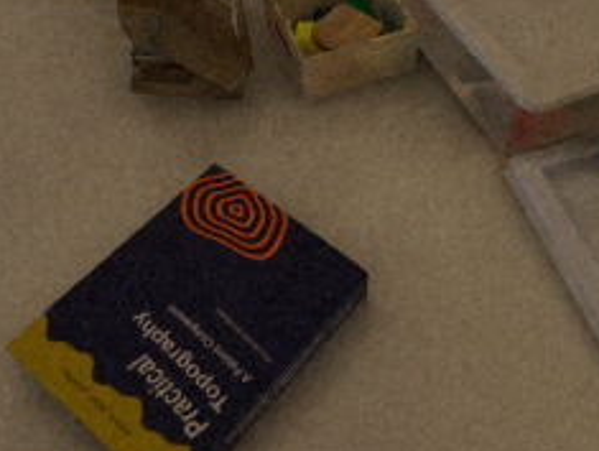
Can you tell if the spot at (556,47) is more than 200 cm away from the camera?
[1] No
[2] Yes
Answer:
[1] No
How much distance separates the camera from the small wooden box at (401,39)?
[1] 43.0 cm
[2] 77.0 cm
Answer:
[2] 77.0 cm
Depth estimate for the blue book at (159,304), please.
[1] 61.8 cm
[2] 13.8 cm
[3] 6.5 cm
[4] 29.2 cm
Answer:
[1] 61.8 cm
Distance between the small wooden box at (401,39) and the blue book at (159,304) please
[1] 37.6 cm
[2] 65.9 cm
[3] 115.6 cm
Answer:
[1] 37.6 cm
Ranking the spot at (110,436) and the spot at (500,11) by distance from the camera, which comes out farther?
[1] the spot at (500,11)
[2] the spot at (110,436)
Answer:
[1] the spot at (500,11)
From this vantage point, how far off is the spot at (516,52)?
[1] 67.1 cm
[2] 39.5 cm
[3] 113.9 cm
Answer:
[1] 67.1 cm
i need the depth for the spot at (319,383)
[1] 25.1 cm
[2] 99.7 cm
[3] 39.7 cm
[4] 62.9 cm
Answer:
[4] 62.9 cm
Estimate depth: the spot at (584,87).
[1] 22.2 cm
[2] 63.8 cm
[3] 37.6 cm
[4] 108.2 cm
Answer:
[2] 63.8 cm
